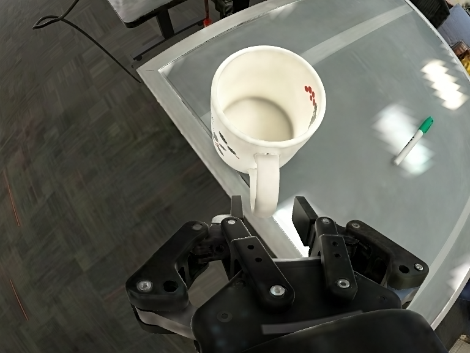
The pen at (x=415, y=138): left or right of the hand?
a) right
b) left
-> a) right
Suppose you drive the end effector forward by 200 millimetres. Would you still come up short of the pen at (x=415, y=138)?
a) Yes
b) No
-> b) No
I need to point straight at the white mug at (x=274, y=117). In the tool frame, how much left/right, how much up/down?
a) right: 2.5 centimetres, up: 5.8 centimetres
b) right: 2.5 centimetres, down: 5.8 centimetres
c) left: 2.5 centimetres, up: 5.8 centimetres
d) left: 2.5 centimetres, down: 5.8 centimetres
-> a) right: 2.5 centimetres, up: 5.8 centimetres
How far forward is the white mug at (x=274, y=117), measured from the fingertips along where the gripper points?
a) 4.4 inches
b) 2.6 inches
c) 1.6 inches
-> a) 4.4 inches
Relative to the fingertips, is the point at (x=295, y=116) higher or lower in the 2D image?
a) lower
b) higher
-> b) higher
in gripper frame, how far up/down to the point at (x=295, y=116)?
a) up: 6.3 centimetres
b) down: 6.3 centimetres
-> a) up: 6.3 centimetres
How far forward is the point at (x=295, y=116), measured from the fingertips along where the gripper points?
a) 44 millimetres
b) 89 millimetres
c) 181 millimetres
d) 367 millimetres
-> b) 89 millimetres
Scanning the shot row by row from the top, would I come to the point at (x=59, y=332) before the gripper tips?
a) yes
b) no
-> b) no
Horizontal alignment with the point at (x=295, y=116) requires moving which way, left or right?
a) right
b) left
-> a) right
